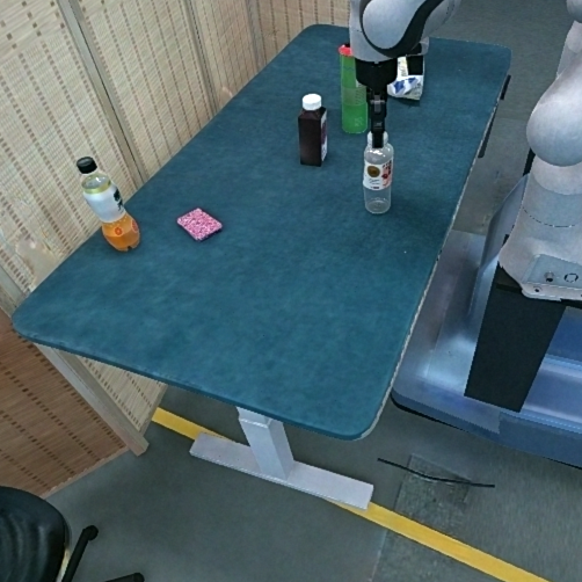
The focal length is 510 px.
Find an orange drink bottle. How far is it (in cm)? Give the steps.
Position in the image: (110, 212)
Opposite edges: (89, 173), (129, 245)
Apparent size = sqrt((129 - 89)^2 + (245 - 173)^2) = 82 px
Actual size: about 17.0 cm
Depth = focal length * actual size / apparent size = 510 * 17.0 / 82 = 105.7 cm
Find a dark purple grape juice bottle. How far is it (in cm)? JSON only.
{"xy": [311, 138], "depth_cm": 117.6}
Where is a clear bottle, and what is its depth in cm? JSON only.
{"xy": [375, 160], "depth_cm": 100.1}
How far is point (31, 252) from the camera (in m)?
1.03
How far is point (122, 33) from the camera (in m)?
1.21
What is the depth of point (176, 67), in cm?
146.3
